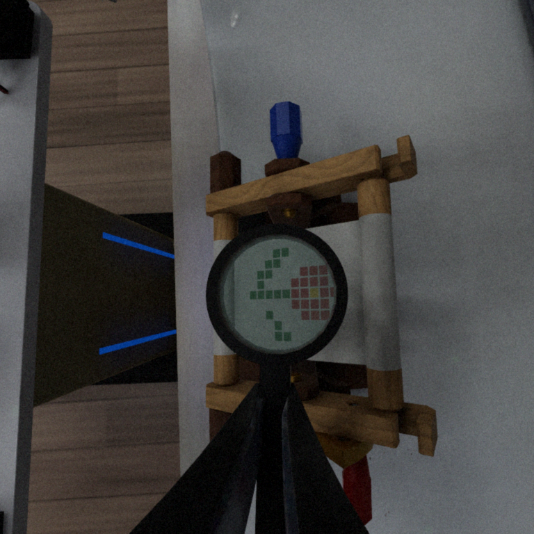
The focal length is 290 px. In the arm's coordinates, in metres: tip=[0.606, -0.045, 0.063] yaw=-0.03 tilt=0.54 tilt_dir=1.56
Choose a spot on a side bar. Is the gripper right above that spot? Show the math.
Side bar: at (247, 195)
Going straight down, the gripper lands at: (293, 339)
Gap right in the image: about -0.026 m
Gap up in the image: about 0.094 m
Image right, in the arm's axes = (cos(yaw), sin(yaw)) = (cos(-0.03), sin(-0.03)) = (1.000, -0.030)
Image up, in the arm's axes = (-sin(yaw), cos(yaw)) = (0.030, 1.000)
Move = gap right * image right + gap up * image up = -0.026 * (1.000, -0.030) + 0.094 * (0.030, 1.000) = (-0.023, 0.095) m
Goal = tip + move = (0.606, -0.045) + (-0.023, 0.095) = (0.583, 0.050) m
Distance to move = sqrt((-0.023)^2 + 0.095^2) = 0.098 m
Lined up (within 0.02 m)? 0.098 >= 0.02, so no
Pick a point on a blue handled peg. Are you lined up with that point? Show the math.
Blue handled peg: at (279, 123)
Going straight down, the gripper lands at: (293, 339)
Gap right in the image: about -0.007 m
Gap up in the image: about 0.133 m
Image right, in the arm's axes = (cos(yaw), sin(yaw)) = (cos(-0.03), sin(-0.03)) = (1.000, -0.030)
Image up, in the arm's axes = (-sin(yaw), cos(yaw)) = (0.030, 1.000)
Move = gap right * image right + gap up * image up = -0.007 * (1.000, -0.030) + 0.133 * (0.030, 1.000) = (-0.003, 0.133) m
Goal = tip + move = (0.606, -0.045) + (-0.003, 0.133) = (0.603, 0.088) m
Distance to move = sqrt((-0.003)^2 + 0.133^2) = 0.133 m
Lined up (within 0.02 m)? 0.133 >= 0.02, so no
